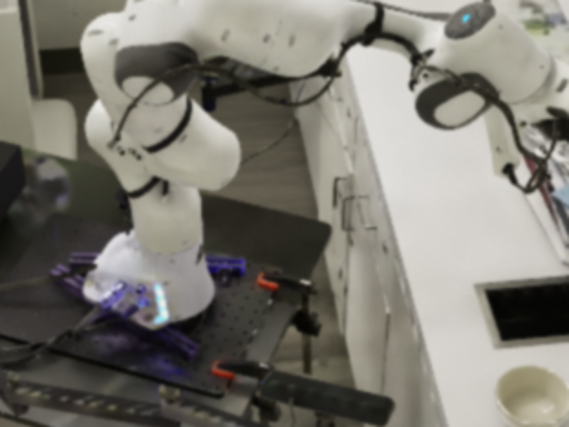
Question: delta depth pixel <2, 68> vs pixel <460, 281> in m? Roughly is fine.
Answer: 1.0

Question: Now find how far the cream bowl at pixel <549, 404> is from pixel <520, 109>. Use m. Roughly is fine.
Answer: 0.7

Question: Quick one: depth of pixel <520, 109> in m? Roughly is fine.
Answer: 1.8

